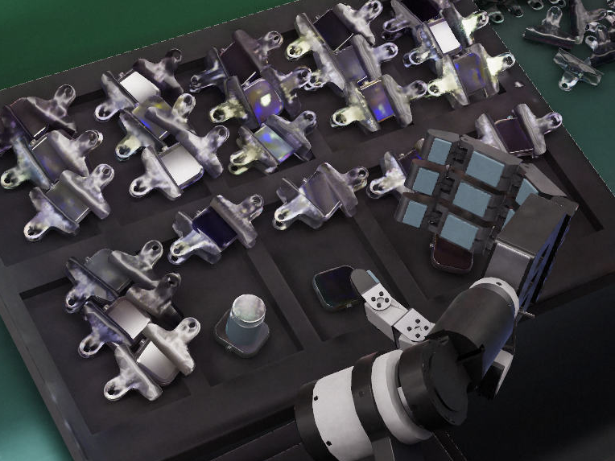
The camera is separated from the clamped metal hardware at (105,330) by 4.7 ft.
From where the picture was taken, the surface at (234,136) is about 5.2 ft away.
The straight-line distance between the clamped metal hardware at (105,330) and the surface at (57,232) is 0.4 ft.
